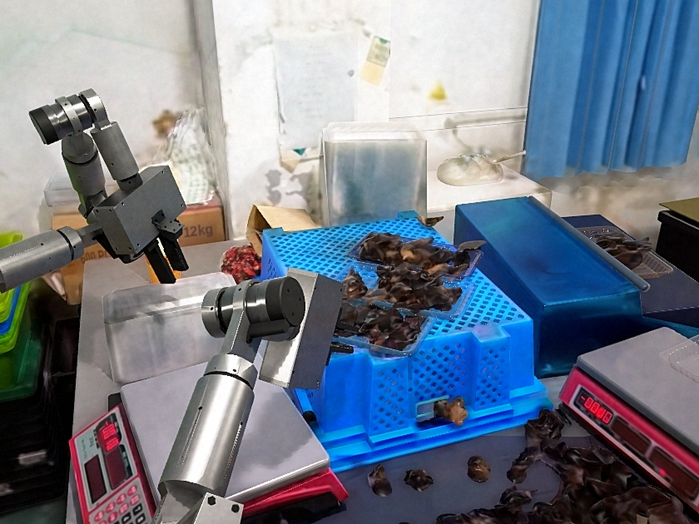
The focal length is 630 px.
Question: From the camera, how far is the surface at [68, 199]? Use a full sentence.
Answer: The camera depth at the surface at [68, 199] is 1.79 metres.

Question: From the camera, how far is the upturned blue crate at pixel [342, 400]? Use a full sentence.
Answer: The camera depth at the upturned blue crate at pixel [342, 400] is 0.99 metres.

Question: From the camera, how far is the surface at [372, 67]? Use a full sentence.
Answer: The camera depth at the surface at [372, 67] is 1.67 metres.

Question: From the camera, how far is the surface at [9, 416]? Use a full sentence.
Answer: The camera depth at the surface at [9, 416] is 1.77 metres.

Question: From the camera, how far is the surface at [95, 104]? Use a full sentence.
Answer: The camera depth at the surface at [95, 104] is 0.92 metres.

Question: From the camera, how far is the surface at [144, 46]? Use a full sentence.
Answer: The camera depth at the surface at [144, 46] is 1.84 metres.

